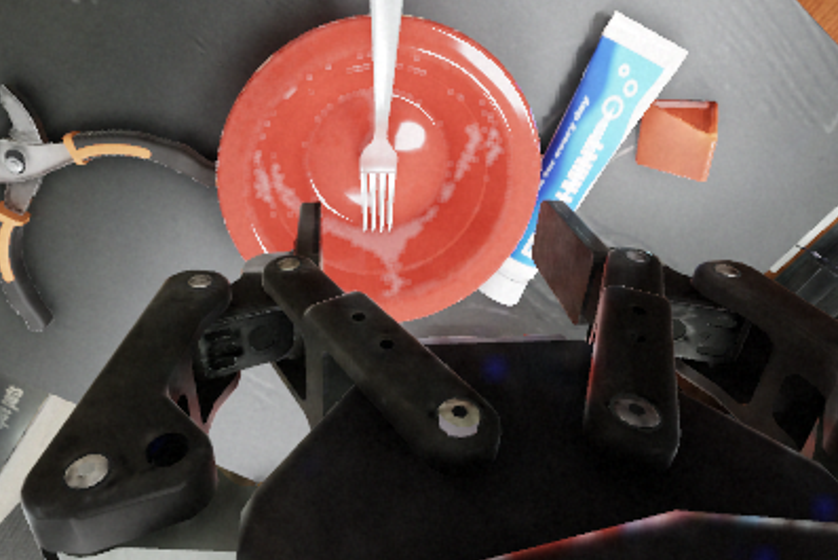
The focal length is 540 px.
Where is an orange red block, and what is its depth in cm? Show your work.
Pixel: (689, 125)
Edge pixels: (672, 173), (683, 99)
Apparent size = √((683 - 672)² + (173 - 99)²) = 75 px
Real size ≈ 4.8 cm
Depth = focal length × real size / apparent size = 540 × 4.8 / 75 = 34.6 cm
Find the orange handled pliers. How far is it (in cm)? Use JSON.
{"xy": [15, 163], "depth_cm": 31.3}
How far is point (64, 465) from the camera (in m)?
0.071
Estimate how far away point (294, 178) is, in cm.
33.1
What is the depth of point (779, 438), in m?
0.105
